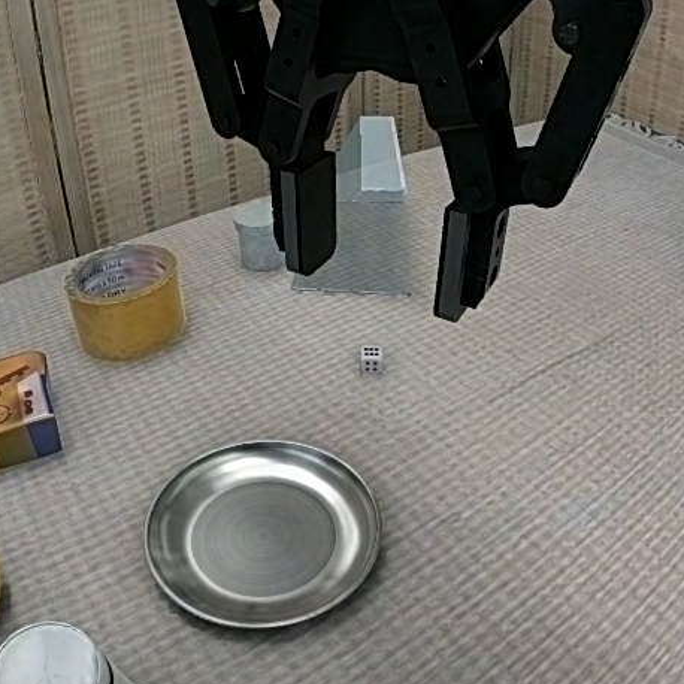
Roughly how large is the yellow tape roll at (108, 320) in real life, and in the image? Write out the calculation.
Physical size ~ 9.2 cm
Opposite edges: (70, 312), (182, 293)
Apparent size = sqrt((182 - 70)**2 + (312 - 293)**2) = 114 px
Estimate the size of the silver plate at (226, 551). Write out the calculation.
Physical size ~ 13.8 cm
Opposite edges: (143, 533), (381, 533)
Apparent size = 381 - 143 = 238 px
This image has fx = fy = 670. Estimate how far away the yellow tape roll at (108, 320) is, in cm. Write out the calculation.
Depth = focal length * physical size / apparent size = 670 * 9.2 / 114 = 54.1 cm
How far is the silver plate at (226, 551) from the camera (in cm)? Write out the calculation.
Depth = focal length * physical size / apparent size = 670 * 13.8 / 238 = 38.8 cm
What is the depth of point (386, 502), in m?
0.40
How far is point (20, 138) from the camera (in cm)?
66.6
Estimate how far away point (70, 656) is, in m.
0.25
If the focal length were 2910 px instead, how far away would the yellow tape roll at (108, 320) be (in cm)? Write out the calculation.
Depth = focal length * physical size / apparent size = 2910 * 9.2 / 114 = 234.8 cm
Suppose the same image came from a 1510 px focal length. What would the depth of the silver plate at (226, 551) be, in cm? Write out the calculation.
Depth = focal length * physical size / apparent size = 1510 * 13.8 / 238 = 87.6 cm
